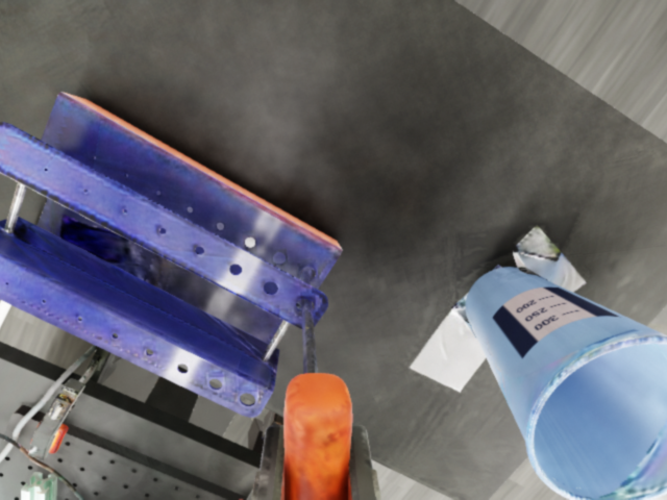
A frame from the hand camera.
| the spot at (122, 127) distance from lens (centimeters) | 24.7 |
| less depth (the orange handled screwdriver at (318, 416) vs the large blue cup at (643, 418)) | orange handled screwdriver |
| the blue tool holder at (148, 275) depth (from camera) (centimeters) | 30.9 |
| camera depth of the spot at (5, 106) (centimeters) | 27.1 |
| shallower of the spot at (450, 270) and the spot at (513, 350) | spot at (513, 350) |
